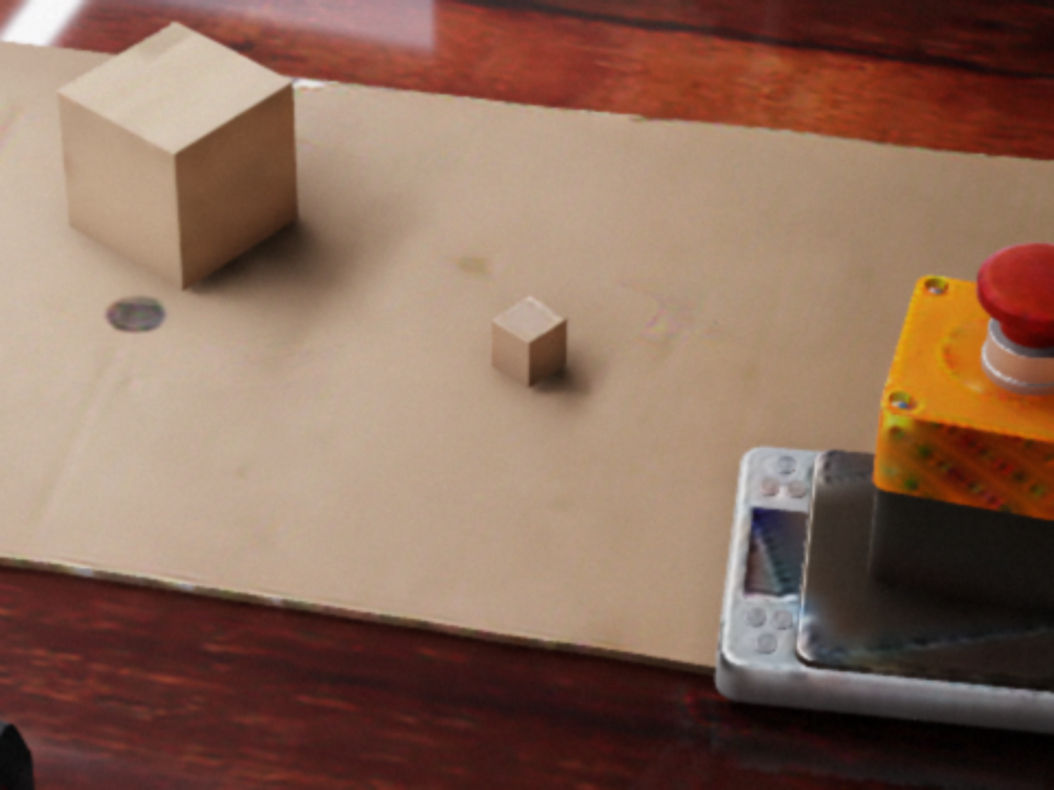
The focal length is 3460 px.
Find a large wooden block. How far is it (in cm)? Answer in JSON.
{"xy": [146, 141], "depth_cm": 119.7}
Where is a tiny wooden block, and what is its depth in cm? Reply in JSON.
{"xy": [534, 352], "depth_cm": 117.2}
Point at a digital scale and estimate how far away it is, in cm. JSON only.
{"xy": [804, 637], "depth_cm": 105.1}
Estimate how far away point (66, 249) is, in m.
1.248
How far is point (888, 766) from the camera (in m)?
1.044
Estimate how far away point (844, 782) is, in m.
1.039
